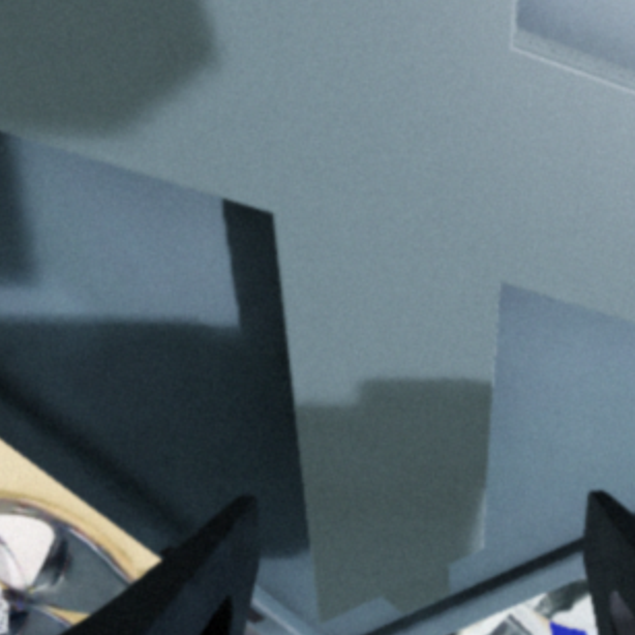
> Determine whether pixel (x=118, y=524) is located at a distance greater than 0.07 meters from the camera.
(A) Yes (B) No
A
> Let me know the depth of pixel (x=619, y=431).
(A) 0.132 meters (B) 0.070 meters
A
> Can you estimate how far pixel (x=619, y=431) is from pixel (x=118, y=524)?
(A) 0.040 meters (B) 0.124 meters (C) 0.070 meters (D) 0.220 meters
B
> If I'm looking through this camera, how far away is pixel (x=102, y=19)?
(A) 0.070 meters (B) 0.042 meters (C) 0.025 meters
A
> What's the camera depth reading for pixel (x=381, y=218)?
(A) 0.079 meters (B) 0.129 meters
A
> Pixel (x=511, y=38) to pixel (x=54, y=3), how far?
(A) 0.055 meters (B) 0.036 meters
A
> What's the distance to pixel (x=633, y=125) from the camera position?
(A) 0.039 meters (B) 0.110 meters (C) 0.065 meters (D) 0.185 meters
C
